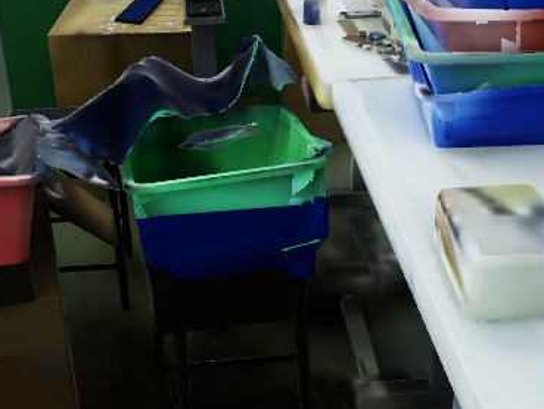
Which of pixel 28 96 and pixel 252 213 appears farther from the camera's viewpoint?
pixel 28 96

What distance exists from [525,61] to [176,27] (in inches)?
63.13

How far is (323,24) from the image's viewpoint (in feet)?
5.55

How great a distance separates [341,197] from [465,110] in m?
1.55

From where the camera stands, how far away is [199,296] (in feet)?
4.75

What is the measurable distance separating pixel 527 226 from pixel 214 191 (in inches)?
22.98

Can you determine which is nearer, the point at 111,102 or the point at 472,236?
the point at 472,236

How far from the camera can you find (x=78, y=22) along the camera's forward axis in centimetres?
256.9

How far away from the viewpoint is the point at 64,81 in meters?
2.58

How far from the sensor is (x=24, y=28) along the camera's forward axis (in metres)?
2.81

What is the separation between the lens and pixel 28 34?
2.82m

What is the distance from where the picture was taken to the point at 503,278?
81.8 centimetres

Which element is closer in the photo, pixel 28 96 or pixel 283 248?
pixel 283 248

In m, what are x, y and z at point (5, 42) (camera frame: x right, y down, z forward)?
(-0.857, -0.521, 2.821)

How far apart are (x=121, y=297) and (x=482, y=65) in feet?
4.43

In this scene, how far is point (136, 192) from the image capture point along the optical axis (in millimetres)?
1308

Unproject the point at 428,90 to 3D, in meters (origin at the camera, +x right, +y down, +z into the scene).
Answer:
(0.194, -0.141, 1.117)

